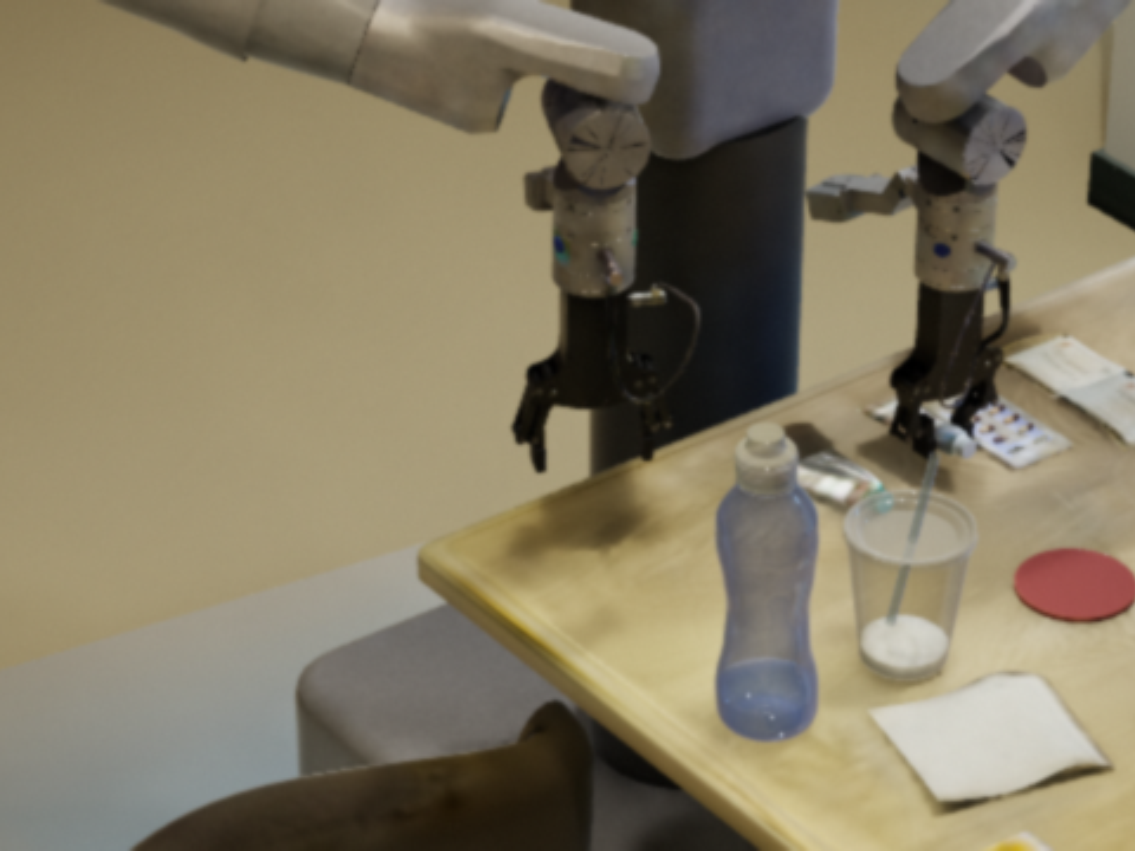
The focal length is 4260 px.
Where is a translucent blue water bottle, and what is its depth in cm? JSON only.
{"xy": [750, 535], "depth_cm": 279.1}
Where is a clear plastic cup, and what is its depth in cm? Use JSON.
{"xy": [887, 611], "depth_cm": 291.2}
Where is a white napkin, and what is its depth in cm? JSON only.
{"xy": [947, 733], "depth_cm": 288.8}
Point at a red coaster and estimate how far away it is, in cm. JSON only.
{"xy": [1081, 601], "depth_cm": 302.7}
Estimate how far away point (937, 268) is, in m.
3.053
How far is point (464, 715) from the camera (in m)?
3.663
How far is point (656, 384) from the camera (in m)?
2.965
